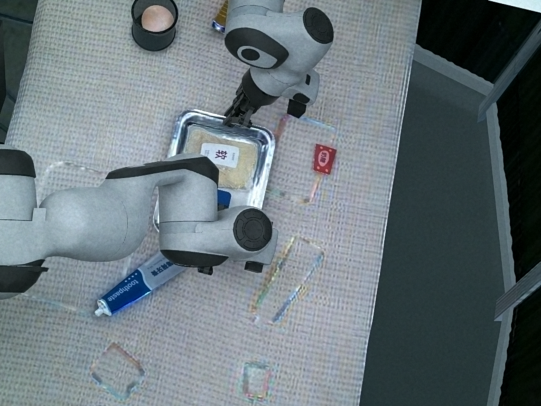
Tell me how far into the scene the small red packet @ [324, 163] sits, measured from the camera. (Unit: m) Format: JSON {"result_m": 2.82}
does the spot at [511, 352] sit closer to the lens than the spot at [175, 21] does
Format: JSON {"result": false}
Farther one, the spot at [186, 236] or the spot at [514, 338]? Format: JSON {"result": "spot at [514, 338]"}
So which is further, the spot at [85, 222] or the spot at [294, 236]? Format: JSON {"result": "spot at [294, 236]"}
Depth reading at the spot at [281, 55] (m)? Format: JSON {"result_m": 2.52}
